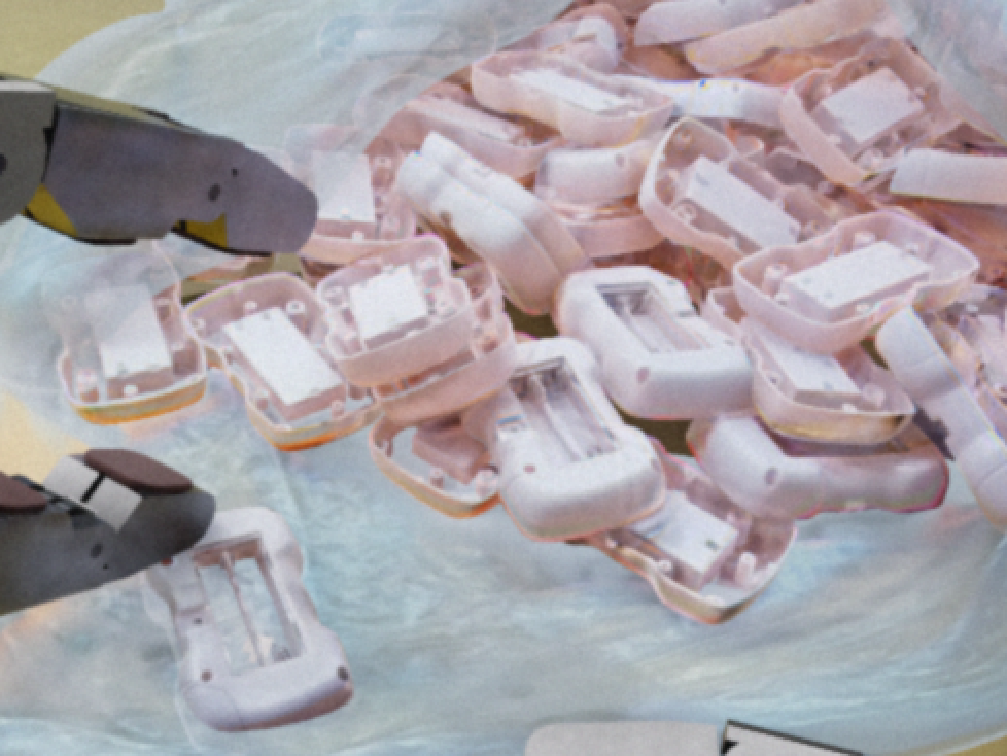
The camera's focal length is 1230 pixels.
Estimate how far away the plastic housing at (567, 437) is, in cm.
43.5
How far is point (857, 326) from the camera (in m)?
0.45
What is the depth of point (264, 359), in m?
0.48
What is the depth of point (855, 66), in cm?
56.5
